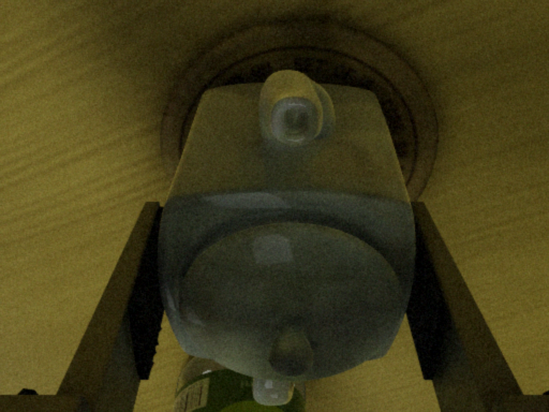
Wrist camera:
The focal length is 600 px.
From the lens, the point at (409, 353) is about 28.9cm away.
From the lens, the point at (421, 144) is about 21.1cm away.
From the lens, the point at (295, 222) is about 13.8cm away.
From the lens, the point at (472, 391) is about 11.8cm away.
